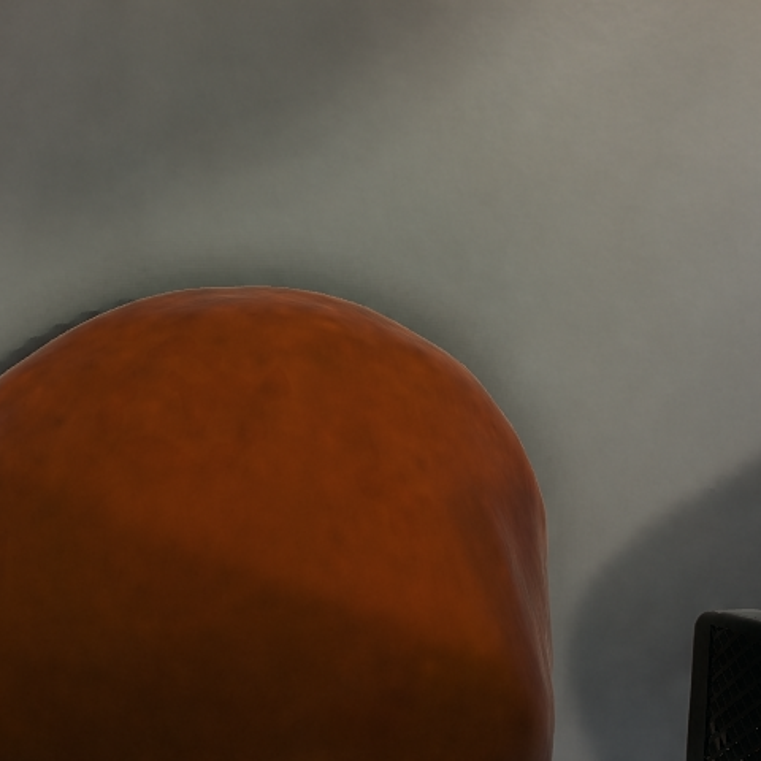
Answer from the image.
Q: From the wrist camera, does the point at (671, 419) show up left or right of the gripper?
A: right
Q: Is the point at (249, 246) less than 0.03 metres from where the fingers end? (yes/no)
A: No
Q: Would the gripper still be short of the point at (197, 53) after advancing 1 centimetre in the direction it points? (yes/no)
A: Yes
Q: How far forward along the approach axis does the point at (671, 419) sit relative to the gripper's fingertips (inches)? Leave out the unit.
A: 1.6
